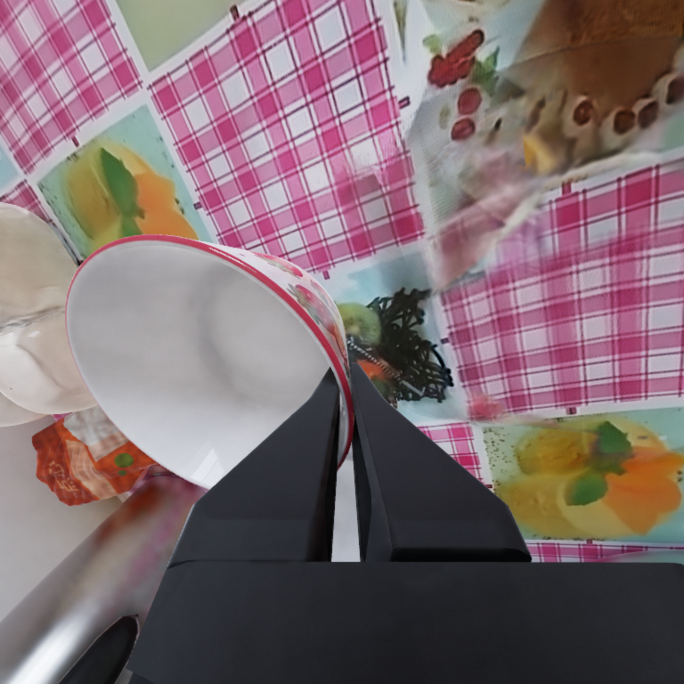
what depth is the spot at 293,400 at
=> approximately 163 mm
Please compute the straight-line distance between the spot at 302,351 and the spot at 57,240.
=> approximately 203 mm
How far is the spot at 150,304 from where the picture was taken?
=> approximately 128 mm
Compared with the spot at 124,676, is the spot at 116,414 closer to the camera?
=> yes
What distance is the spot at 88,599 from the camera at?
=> approximately 214 mm
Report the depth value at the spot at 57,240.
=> approximately 206 mm
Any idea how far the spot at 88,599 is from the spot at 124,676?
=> approximately 57 mm
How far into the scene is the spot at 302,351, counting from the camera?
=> approximately 153 mm
